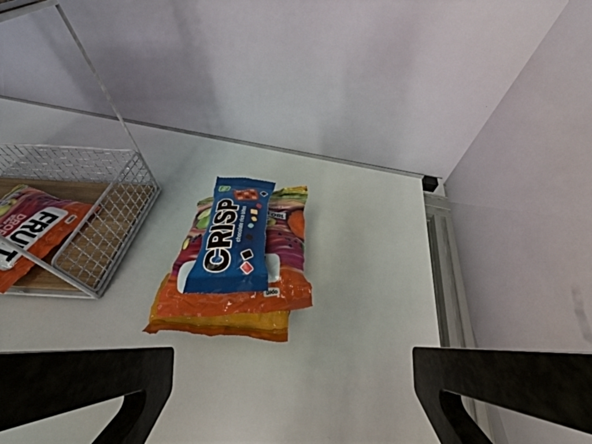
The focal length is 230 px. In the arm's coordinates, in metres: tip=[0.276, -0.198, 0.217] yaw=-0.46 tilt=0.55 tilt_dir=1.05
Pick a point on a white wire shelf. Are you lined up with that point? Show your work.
White wire shelf: at (74, 294)
Going straight down, the gripper lands at: (288, 390)
Gap right in the picture ≈ -0.264 m
Gap up in the picture ≈ 0.096 m
Picture right, in the arm's axes = (cos(yaw), sin(yaw)) = (cos(-0.46), sin(-0.46)) = (0.896, -0.444)
Picture up, in the arm's axes = (-sin(yaw), cos(yaw)) = (0.444, 0.896)
Move = gap right × picture right + gap up × picture up = -0.264 × (0.896, -0.444) + 0.096 × (0.444, 0.896) = (-0.194, 0.203) m
New position = tip + move = (0.276, -0.198) + (-0.194, 0.203) = (0.082, 0.005) m
Distance to move = √((-0.194)² + 0.203²) = 0.281 m
Lined up (within 0.02 m)? 0.281 ≥ 0.02, so no
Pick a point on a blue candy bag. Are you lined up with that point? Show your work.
Blue candy bag: at (224, 270)
Going straight down, the gripper lands at: (288, 390)
Gap right in the picture ≈ -0.052 m
Gap up in the picture ≈ 0.074 m
Picture right, in the arm's axes = (cos(yaw), sin(yaw)) = (cos(-0.46), sin(-0.46)) = (0.896, -0.444)
Picture up, in the arm's axes = (-sin(yaw), cos(yaw)) = (0.444, 0.896)
Move = gap right × picture right + gap up × picture up = -0.052 × (0.896, -0.444) + 0.074 × (0.444, 0.896) = (-0.014, 0.089) m
New position = tip + move = (0.276, -0.198) + (-0.014, 0.089) = (0.262, -0.109) m
Distance to move = √((-0.014)² + 0.089²) = 0.090 m
Lined up (within 0.02 m)? 0.090 ≥ 0.02, so no
